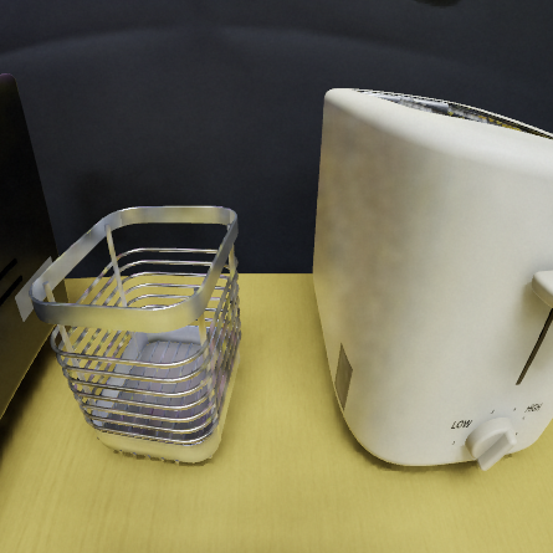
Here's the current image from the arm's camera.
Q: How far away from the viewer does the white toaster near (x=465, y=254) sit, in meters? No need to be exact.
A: Approximately 0.11 meters
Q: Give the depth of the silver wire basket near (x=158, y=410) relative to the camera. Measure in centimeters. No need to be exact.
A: Approximately 20 centimeters
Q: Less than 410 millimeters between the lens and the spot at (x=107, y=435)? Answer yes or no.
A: Yes
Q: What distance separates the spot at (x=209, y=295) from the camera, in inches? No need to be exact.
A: Approximately 6 inches
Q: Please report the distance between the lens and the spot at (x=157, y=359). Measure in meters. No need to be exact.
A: Approximately 0.24 meters
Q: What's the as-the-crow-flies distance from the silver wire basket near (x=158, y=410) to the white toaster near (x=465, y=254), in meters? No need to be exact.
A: Approximately 0.18 meters
